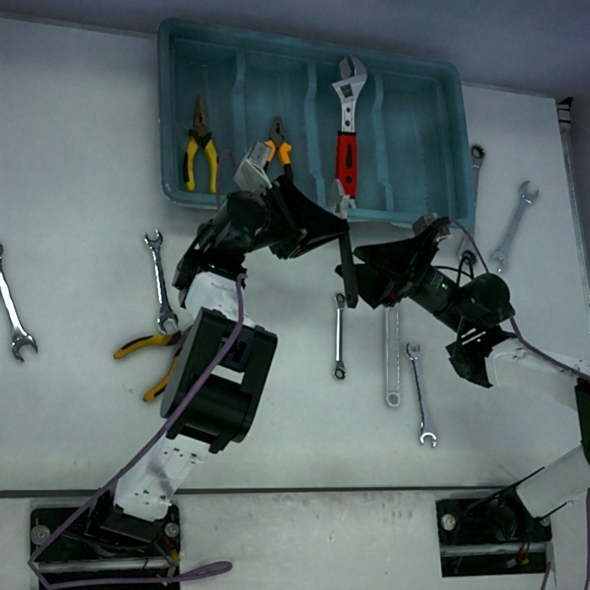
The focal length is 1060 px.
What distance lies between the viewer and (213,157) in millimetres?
1631

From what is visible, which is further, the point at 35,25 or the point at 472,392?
the point at 472,392

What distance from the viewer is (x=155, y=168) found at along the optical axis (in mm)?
1611

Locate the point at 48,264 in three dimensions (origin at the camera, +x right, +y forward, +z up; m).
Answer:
(-0.351, 1.504, 0.043)

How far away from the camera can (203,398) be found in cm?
112.0

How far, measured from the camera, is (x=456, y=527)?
1618 millimetres

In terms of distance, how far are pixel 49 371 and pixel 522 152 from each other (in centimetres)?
93.6

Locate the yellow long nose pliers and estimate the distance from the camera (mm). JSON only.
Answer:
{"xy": [207, 148], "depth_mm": 1633}

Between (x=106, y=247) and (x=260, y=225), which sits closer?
(x=260, y=225)

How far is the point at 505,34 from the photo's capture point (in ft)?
5.79

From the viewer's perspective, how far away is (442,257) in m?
1.77

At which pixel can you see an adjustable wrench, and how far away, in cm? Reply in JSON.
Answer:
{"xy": [353, 289], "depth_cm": 144.7}

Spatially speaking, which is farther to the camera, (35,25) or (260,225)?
(35,25)

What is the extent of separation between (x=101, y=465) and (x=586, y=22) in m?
1.05

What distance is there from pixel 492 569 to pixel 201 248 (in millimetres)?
699

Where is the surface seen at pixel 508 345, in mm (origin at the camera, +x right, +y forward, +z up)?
(296, 1463, -70)

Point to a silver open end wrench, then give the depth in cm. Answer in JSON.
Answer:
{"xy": [504, 249], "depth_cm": 181.1}

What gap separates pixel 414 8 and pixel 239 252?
1.906ft

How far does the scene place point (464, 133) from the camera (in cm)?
174.0

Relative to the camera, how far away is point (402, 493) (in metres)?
1.61
